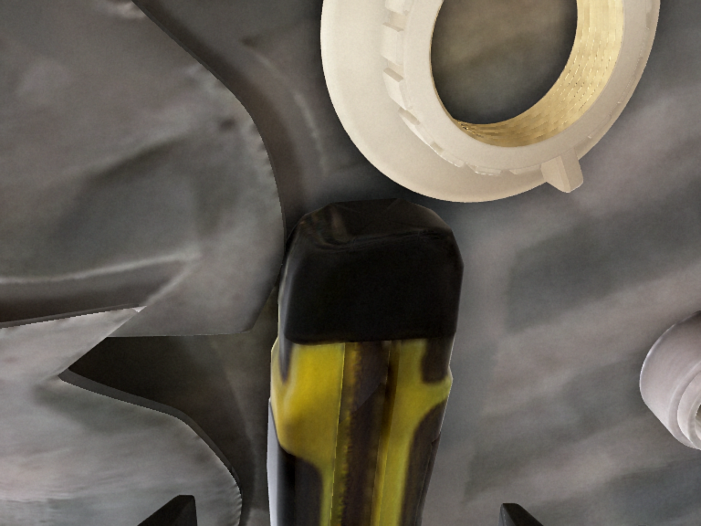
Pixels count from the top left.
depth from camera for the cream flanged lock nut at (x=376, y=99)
Roughly 9.9 cm.

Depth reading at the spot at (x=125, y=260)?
Roughly 9.3 cm.

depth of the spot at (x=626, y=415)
Roughly 15.6 cm.

